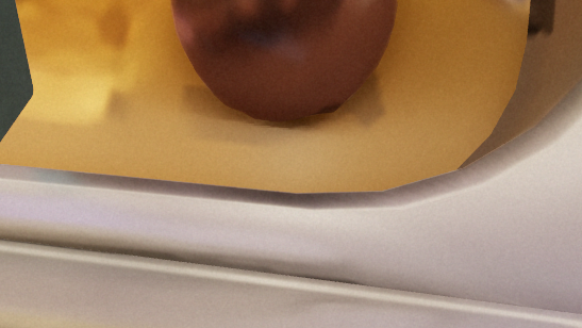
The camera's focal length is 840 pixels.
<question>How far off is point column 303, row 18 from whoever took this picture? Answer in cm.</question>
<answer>Roughly 19.3 centimetres.</answer>
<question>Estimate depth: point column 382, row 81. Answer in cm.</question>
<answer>The depth is 21.0 centimetres.</answer>
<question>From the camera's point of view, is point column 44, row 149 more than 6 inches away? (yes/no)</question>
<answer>Yes</answer>
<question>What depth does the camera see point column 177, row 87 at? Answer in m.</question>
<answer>Estimated at 0.213 metres.</answer>
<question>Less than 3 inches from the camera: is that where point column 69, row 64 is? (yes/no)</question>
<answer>No</answer>
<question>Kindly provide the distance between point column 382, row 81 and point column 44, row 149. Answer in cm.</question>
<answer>It's about 8.5 centimetres.</answer>
